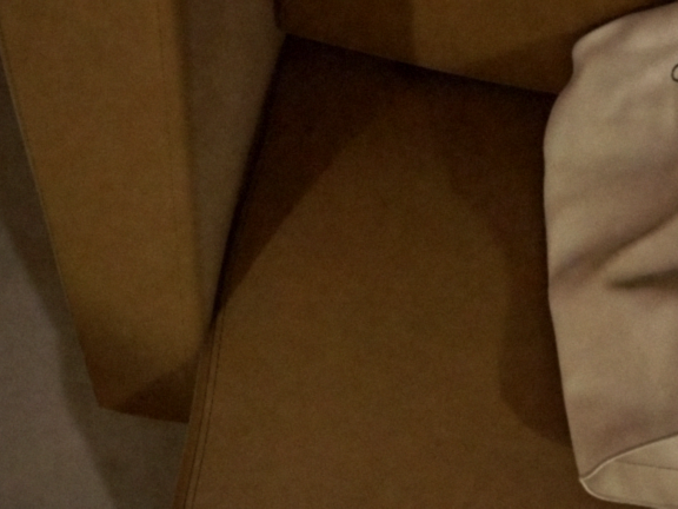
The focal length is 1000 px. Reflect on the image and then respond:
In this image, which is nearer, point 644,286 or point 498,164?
point 644,286

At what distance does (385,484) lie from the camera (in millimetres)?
690

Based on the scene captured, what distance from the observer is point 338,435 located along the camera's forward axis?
0.698 metres

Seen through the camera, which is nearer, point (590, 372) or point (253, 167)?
point (590, 372)

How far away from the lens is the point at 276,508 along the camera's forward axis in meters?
0.694

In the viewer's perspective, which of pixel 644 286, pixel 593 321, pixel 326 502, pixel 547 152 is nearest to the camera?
pixel 644 286

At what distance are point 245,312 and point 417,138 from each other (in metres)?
0.202

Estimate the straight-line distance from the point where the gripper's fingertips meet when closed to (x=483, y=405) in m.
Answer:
0.593

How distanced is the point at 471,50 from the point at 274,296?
256 millimetres

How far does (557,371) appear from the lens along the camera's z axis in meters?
0.706

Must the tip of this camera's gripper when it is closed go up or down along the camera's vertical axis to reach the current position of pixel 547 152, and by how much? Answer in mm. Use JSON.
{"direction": "up", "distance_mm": 92}

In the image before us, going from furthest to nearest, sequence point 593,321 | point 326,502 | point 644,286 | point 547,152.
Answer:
point 547,152 > point 326,502 > point 593,321 > point 644,286

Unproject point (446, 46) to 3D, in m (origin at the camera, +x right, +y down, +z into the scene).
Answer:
(0.087, -0.167, 0.802)

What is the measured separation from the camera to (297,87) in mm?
855

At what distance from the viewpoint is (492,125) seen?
817 mm

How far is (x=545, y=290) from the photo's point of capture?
728 mm

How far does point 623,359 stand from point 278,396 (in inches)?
9.43

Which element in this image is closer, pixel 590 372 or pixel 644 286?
pixel 644 286

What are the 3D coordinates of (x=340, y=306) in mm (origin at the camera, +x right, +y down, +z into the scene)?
(1, 38, 722)

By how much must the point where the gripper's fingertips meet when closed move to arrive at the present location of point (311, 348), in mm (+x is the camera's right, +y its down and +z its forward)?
(-18, 54, 594)

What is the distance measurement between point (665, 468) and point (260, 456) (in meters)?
0.275

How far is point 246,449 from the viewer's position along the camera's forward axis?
702 mm

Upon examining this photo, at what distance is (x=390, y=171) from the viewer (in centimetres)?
77.6

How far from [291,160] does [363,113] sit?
0.081 meters

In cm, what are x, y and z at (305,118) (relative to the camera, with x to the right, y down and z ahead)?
(-2.8, -11.2, 82.2)

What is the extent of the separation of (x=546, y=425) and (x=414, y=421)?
92mm

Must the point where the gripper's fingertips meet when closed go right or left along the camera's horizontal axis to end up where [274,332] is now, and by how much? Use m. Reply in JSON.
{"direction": "left", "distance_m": 0.044}
